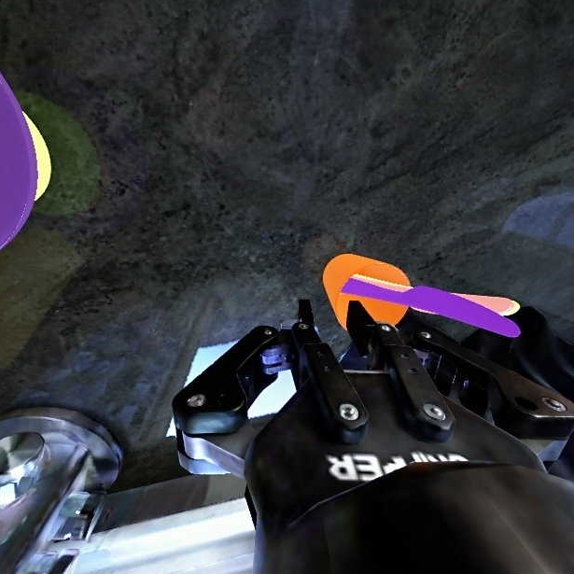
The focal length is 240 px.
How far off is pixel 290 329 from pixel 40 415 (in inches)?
15.10

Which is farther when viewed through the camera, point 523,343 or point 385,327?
point 523,343

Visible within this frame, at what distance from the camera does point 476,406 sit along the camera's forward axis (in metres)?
0.102

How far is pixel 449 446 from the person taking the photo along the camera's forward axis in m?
0.066

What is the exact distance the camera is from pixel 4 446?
256mm

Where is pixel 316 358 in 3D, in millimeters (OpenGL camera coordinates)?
(12, -30, -92)

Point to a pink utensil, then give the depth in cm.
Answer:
(500,302), 16.9 cm

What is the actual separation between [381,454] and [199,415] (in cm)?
5.3

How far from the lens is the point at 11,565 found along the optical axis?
0.221 m

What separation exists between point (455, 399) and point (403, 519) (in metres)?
0.096

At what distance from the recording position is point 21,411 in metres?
0.307

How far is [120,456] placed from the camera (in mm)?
348

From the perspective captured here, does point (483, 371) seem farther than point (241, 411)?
Yes

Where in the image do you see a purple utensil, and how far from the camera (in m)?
(457, 310), 0.188 m

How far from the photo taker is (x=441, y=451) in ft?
0.212

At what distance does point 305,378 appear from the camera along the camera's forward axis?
0.101 metres

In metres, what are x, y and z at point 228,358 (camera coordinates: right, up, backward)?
(-0.024, -0.031, -0.097)

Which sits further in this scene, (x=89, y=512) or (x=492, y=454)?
(x=89, y=512)
